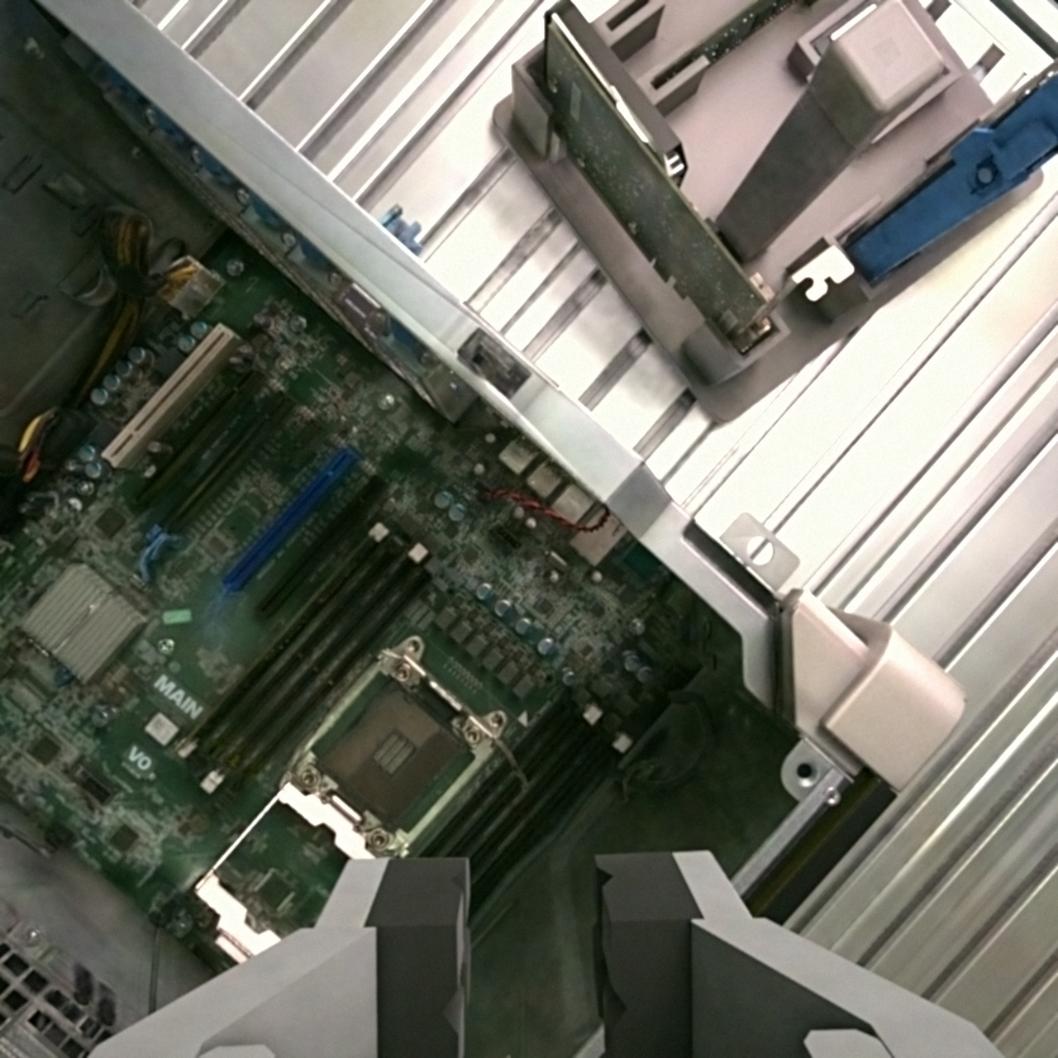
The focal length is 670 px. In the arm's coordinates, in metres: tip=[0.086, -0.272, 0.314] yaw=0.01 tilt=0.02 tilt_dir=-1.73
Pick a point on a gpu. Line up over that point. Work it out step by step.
Gpu: at (651, 161)
Where the gripper would land: (520, 621)
Offset right in the image ≈ 0.056 m
Offset up in the image ≈ 0.196 m
Image right, in the arm's axes = (cos(yaw), sin(yaw)) = (cos(0.01), sin(0.01)) = (1.000, 0.010)
Image up, in the arm's axes = (-sin(yaw), cos(yaw)) = (-0.010, 1.000)
Move = offset right * image right + offset up * image up = 0.056 * (1.000, 0.010) + 0.196 * (-0.010, 1.000) = (0.054, 0.197) m
Goal = tip + move = (0.086, -0.272) + (0.054, 0.197) = (0.140, -0.075) m
Length of the move = sqrt(0.054^2 + 0.197^2) = 0.204 m
Lined up before moving (within 0.02 m)? 0.204 >= 0.02, so no
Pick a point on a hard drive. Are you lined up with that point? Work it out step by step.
Hard drive: at (1003, 133)
Where the gripper would land: (520, 621)
Offset right in the image ≈ 0.160 m
Offset up in the image ≈ 0.174 m
Image right, in the arm's axes = (cos(yaw), sin(yaw)) = (cos(0.01), sin(0.01)) = (1.000, 0.010)
Image up, in the arm's axes = (-sin(yaw), cos(yaw)) = (-0.010, 1.000)
Move = offset right * image right + offset up * image up = 0.160 * (1.000, 0.010) + 0.174 * (-0.010, 1.000) = (0.158, 0.176) m
Goal = tip + move = (0.086, -0.272) + (0.158, 0.176) = (0.244, -0.096) m
Length of the move = sqrt(0.158^2 + 0.176^2) = 0.237 m
Lined up (within 0.02 m)? 0.237 >= 0.02, so no
